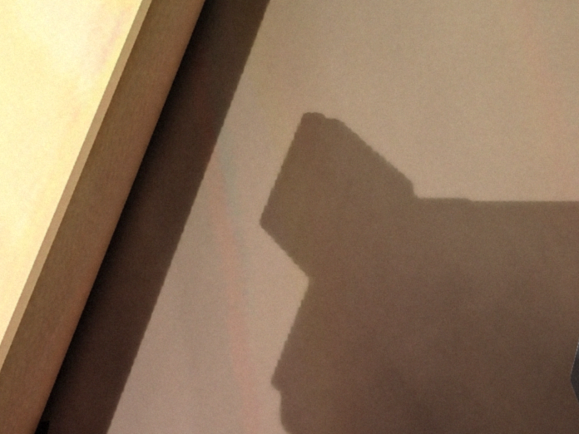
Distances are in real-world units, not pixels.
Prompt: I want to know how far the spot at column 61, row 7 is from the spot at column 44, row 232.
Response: 0.040 metres.

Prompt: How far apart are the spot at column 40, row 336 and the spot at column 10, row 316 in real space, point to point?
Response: 0.014 metres.

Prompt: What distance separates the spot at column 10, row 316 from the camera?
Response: 0.128 metres.

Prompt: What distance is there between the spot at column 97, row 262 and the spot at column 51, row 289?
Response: 0.022 metres.

